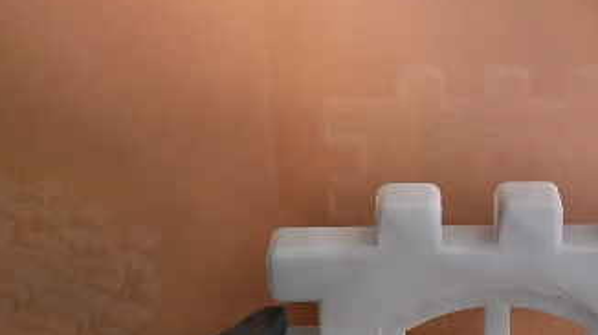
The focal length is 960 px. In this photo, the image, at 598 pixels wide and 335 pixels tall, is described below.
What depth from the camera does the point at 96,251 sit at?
5.81 inches

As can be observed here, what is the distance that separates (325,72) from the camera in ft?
0.429

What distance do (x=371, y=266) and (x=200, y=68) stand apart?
0.040 meters

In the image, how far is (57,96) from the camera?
0.138 metres

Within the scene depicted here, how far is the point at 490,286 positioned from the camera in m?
0.111

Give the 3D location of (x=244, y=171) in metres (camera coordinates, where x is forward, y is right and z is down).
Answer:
(0.139, -0.008, 0.000)

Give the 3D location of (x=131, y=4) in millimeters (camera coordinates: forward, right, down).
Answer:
(131, -22, -22)

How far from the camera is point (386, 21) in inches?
4.98

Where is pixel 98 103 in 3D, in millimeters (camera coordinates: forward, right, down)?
(138, -28, -9)

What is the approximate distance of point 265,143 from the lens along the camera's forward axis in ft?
0.448

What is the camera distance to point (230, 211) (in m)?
0.142

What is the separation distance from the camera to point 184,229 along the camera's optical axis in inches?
5.67

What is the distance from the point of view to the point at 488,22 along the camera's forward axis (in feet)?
0.409
